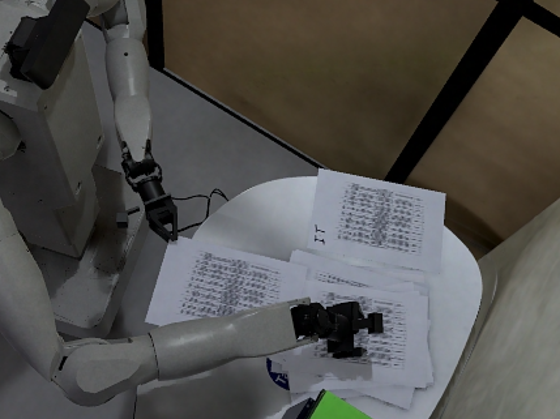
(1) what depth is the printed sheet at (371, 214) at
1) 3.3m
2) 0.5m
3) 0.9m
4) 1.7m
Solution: 4
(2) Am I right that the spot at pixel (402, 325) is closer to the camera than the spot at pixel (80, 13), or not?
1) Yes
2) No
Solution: 2
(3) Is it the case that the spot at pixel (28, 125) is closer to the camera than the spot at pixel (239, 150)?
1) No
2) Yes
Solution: 2
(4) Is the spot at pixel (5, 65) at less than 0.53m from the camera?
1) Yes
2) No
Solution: 2
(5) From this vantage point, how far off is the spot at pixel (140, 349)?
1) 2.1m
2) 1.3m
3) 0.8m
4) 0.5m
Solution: 2
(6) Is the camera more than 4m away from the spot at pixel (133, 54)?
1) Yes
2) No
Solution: 2
